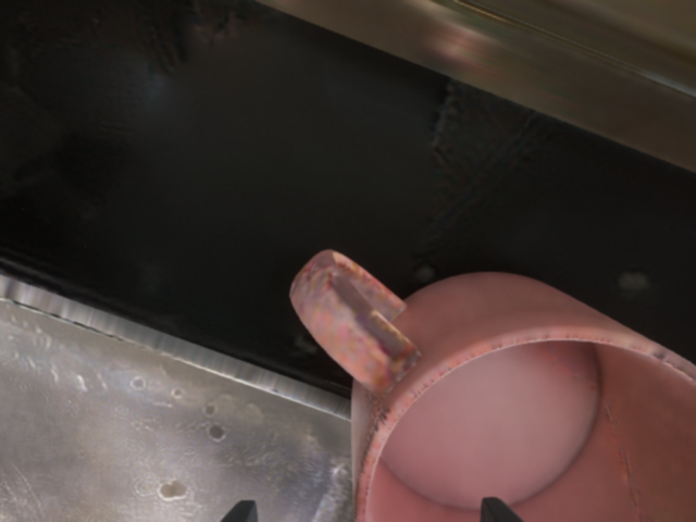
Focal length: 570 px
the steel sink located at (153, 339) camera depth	16.9 centimetres
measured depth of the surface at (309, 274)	11.8 centimetres
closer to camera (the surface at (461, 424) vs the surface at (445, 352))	the surface at (445, 352)
